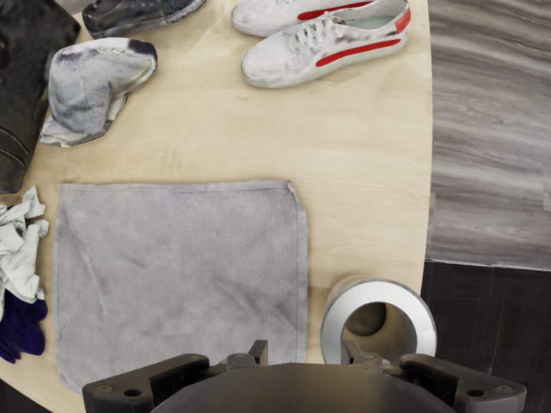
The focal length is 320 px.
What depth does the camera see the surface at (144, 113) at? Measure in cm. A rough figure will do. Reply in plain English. 43 centimeters from the camera.
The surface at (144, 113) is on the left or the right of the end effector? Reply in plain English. From what I can see, left.
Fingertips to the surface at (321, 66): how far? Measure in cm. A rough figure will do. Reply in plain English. roughly 36 centimeters
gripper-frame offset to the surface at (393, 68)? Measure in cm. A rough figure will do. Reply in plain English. I'd say 12 centimeters right, 32 centimeters up and 20 centimeters forward.
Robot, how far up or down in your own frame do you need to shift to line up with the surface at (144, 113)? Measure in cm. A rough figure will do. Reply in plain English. About 28 centimeters up.
